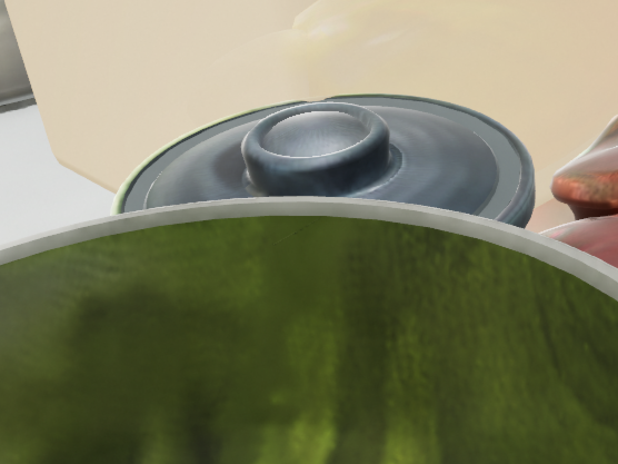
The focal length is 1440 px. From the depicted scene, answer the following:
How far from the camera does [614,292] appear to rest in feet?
0.729

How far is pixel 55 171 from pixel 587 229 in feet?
0.732

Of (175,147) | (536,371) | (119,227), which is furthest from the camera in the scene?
(175,147)

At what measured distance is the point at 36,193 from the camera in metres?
0.537

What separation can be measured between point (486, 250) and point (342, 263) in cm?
2.9

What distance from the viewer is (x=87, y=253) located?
0.261 metres

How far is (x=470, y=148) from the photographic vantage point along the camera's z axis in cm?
35.5

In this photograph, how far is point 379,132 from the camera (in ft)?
1.121

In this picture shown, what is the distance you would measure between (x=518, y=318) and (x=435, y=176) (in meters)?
0.104

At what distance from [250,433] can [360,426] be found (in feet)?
0.070

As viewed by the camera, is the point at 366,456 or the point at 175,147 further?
the point at 175,147

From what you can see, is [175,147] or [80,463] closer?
[80,463]

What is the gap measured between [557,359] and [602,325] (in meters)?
0.014

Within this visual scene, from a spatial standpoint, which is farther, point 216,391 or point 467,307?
point 216,391

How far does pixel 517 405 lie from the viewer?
0.246 m

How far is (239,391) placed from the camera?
0.889ft

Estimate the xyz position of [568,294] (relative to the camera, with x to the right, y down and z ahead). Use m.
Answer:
(0.042, 0.010, 0.231)

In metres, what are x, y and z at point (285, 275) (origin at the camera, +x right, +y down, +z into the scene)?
(-0.004, 0.008, 0.263)

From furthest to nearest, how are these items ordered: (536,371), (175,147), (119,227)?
(175,147), (119,227), (536,371)

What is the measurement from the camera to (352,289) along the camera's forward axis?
26.0 cm

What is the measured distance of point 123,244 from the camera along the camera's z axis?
0.262 meters

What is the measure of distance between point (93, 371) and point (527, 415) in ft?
0.264

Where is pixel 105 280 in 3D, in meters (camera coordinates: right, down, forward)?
(-0.037, 0.009, 0.264)
